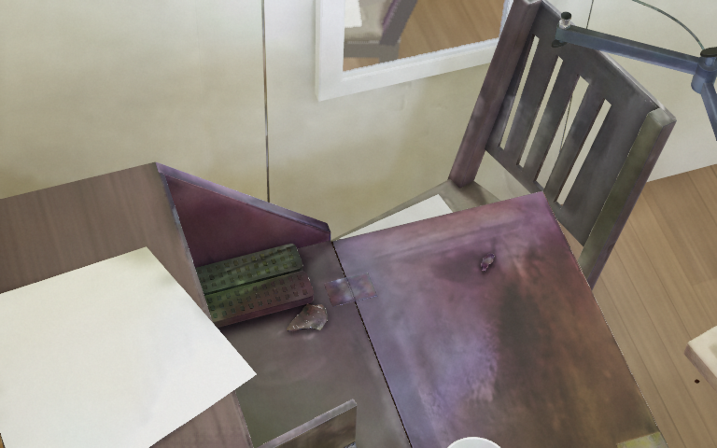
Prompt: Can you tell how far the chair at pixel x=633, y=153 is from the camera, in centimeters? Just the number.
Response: 241

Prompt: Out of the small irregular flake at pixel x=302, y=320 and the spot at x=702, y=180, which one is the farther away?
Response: spot at x=702, y=180

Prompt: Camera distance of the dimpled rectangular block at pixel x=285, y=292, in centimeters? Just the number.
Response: 221

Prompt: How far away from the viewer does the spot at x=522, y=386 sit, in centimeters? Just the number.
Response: 217

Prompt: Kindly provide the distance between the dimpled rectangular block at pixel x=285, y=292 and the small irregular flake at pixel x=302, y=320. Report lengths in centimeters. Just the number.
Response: 5

